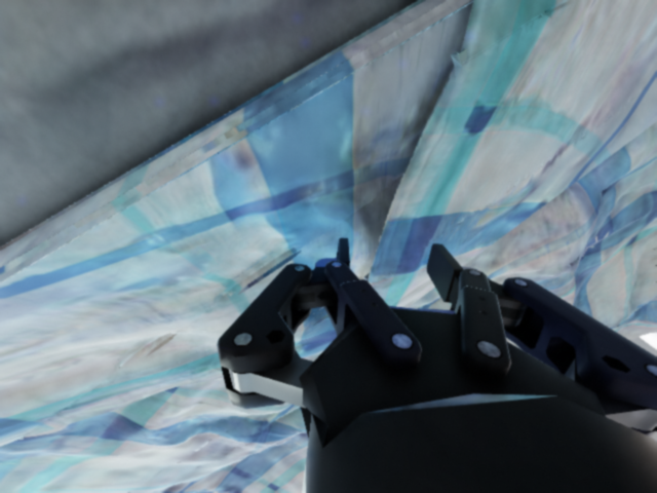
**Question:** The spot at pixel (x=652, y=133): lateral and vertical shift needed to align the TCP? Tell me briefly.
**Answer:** 9.8 in to the right and 3.0 in up.

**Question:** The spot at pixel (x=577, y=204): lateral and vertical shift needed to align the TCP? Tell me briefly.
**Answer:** 8.1 in to the right and 0.4 in up.

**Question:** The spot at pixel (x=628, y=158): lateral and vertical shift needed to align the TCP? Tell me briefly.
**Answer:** 9.3 in to the right and 2.1 in up.

